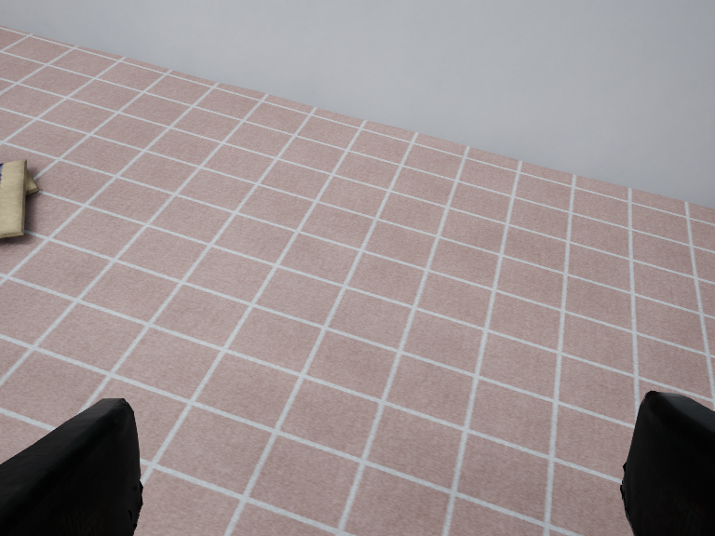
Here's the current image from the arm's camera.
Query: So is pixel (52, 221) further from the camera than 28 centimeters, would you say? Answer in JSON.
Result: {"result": true}
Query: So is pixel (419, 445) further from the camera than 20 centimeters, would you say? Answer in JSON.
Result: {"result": true}
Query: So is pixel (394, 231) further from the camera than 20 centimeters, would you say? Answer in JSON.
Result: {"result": true}
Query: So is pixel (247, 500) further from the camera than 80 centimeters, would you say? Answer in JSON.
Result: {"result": false}
